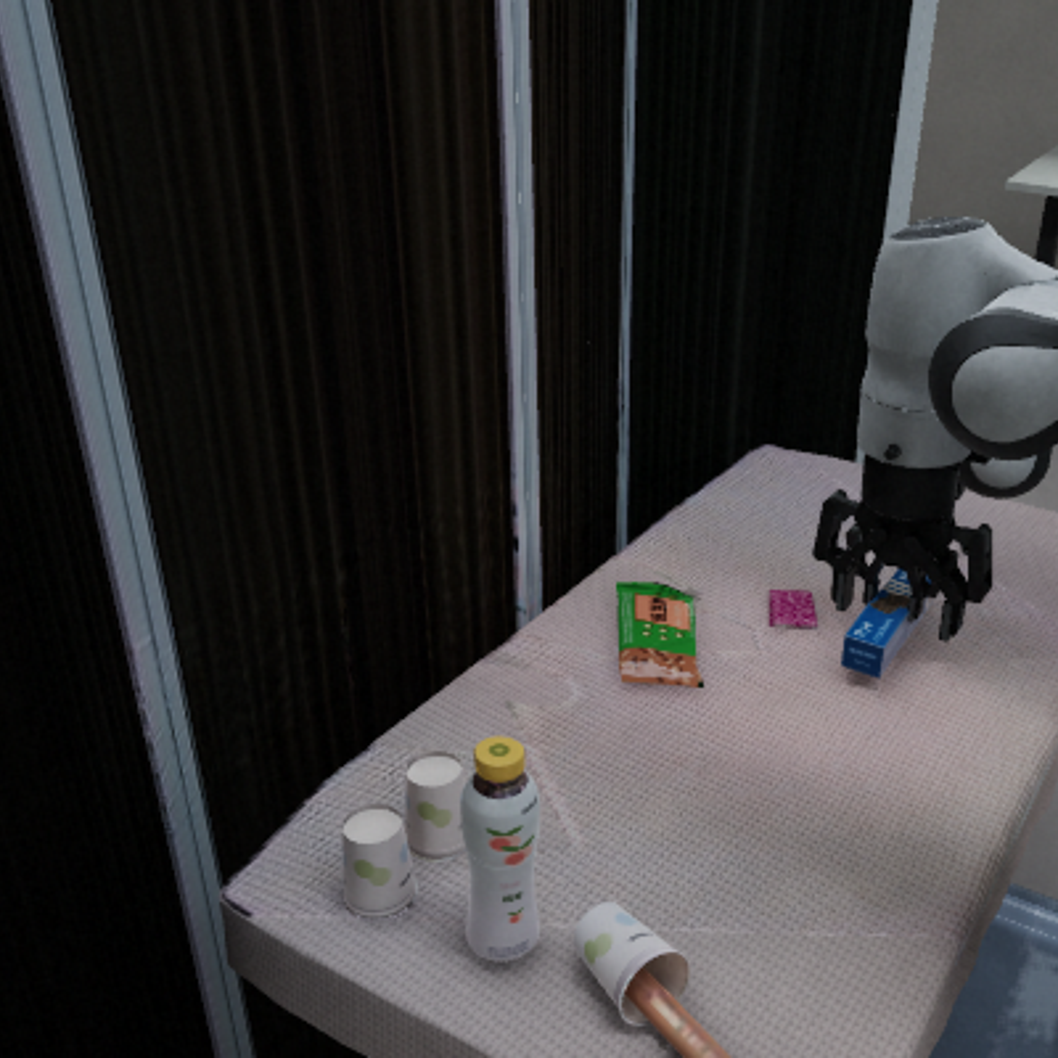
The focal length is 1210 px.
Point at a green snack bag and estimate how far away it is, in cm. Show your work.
Location: (657, 628)
Edges: (619, 634), (694, 634)
Size in the image = 694 - 619 = 75 px
Real size ~ 9.4 cm
Depth = focal length * real size / size in the image = 1210 * 9.4 / 75 = 151.7 cm
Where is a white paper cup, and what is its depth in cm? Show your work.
Location: (614, 945)
Edges: (600, 981), (658, 938)
Size in the image = sqrt((658 - 600)**2 + (981 - 938)**2) = 72 px
Real size ~ 6.0 cm
Depth = focal length * real size / size in the image = 1210 * 6.0 / 72 = 100.8 cm
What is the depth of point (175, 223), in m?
1.086
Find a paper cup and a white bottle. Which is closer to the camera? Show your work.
Paper cup: at (379, 874), depth ~ 109.0 cm
White bottle: at (498, 829), depth ~ 99.0 cm
Depths: 99.0 < 109.0
Closer to the camera: white bottle
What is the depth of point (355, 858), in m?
1.085
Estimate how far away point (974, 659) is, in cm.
150.8
